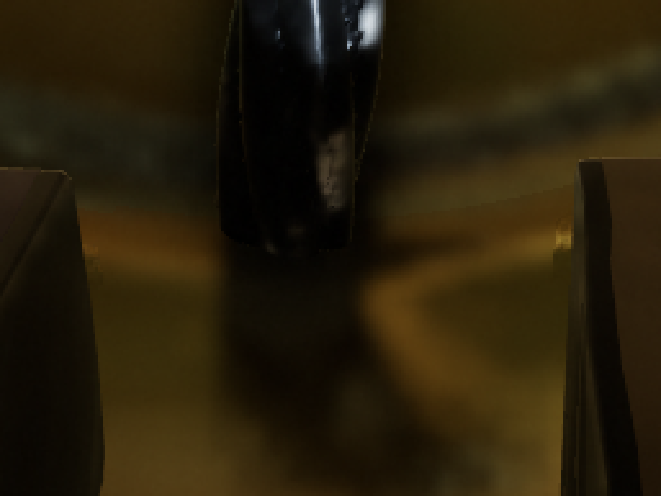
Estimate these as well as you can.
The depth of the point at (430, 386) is 17.8 cm.
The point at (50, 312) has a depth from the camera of 8.6 cm.
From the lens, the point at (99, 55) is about 19.1 cm away.
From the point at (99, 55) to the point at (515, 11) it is 5.0 cm.
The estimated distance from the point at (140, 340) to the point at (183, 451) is 1.8 cm.
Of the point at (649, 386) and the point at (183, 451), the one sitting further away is the point at (183, 451).
